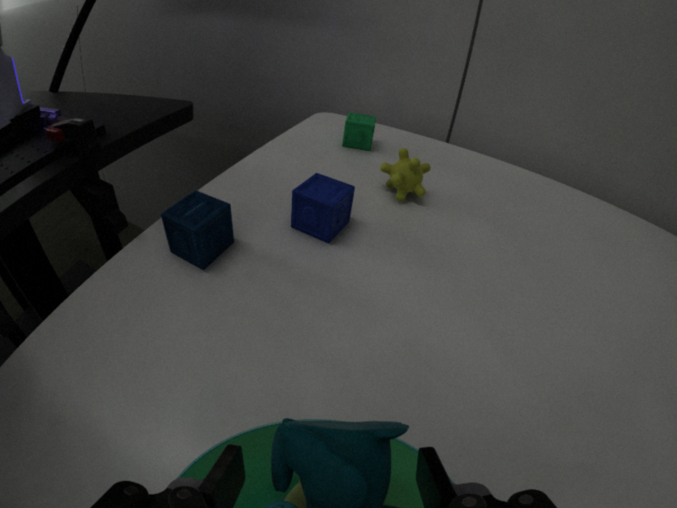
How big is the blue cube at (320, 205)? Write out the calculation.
Physical size ≈ 7.4 cm
Edge pixels: (310, 235), (330, 177)
Size in the image = √((330 - 310)² + (235 - 177)²) = 61 px
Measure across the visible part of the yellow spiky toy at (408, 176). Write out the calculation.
Physical size ≈ 6.2 cm
Edge pixels: (397, 162), (424, 195)
Size in the image = √((424 - 397)² + (195 - 162)²) = 43 px
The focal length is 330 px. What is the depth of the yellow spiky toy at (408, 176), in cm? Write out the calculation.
Distance = focal length · physical size / size in the image = 330 · 6.2 / 43 = 47.6 cm
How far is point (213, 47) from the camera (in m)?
0.765
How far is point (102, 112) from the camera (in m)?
0.407
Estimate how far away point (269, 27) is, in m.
0.688
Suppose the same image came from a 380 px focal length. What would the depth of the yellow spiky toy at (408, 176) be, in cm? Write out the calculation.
Distance = focal length · physical size / size in the image = 380 · 6.2 / 43 = 54.8 cm
